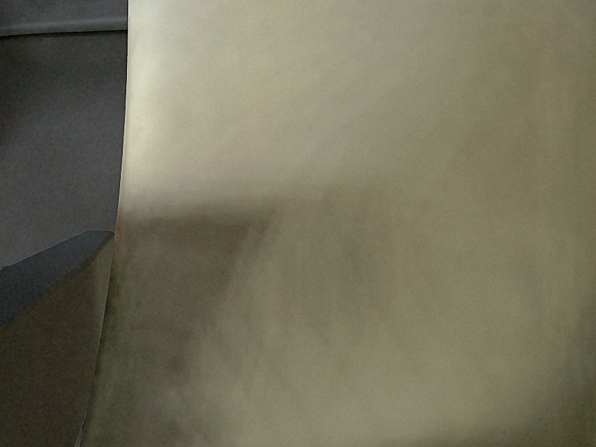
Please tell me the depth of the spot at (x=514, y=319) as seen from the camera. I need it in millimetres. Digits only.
91
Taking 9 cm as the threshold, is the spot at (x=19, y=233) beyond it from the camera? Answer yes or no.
Yes
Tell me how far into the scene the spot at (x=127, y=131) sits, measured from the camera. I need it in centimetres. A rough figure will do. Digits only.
10
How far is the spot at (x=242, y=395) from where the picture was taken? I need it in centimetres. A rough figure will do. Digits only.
9
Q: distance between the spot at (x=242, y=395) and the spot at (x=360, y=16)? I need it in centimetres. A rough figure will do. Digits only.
5
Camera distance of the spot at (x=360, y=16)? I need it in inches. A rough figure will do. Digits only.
4
